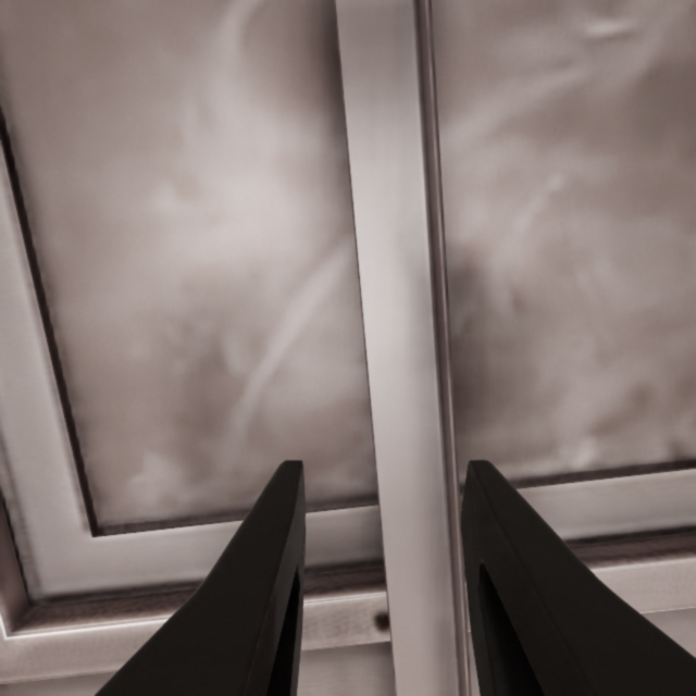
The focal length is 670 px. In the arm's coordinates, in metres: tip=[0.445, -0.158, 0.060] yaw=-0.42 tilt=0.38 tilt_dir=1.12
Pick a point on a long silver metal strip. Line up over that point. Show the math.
Long silver metal strip: at (411, 235)
Where the gripper would land: (363, 352)
Error right in the picture: about 0.011 m
Error up in the picture: about 0.034 m
Picture right, in the arm's axes = (cos(yaw), sin(yaw)) = (cos(-0.42), sin(-0.42)) = (0.913, -0.408)
Picture up, in the arm's axes = (-sin(yaw), cos(yaw)) = (0.408, 0.913)
Move = error right * picture right + error up * picture up = 0.011 * (0.913, -0.408) + 0.034 * (0.408, 0.913) = (0.024, 0.027) m
New position = tip + move = (0.445, -0.158) + (0.024, 0.027) = (0.469, -0.131) m
Distance to move = sqrt(0.024^2 + 0.027^2) = 0.036 m
Lined up already (within 0.02 m)? 0.036 >= 0.02, so no
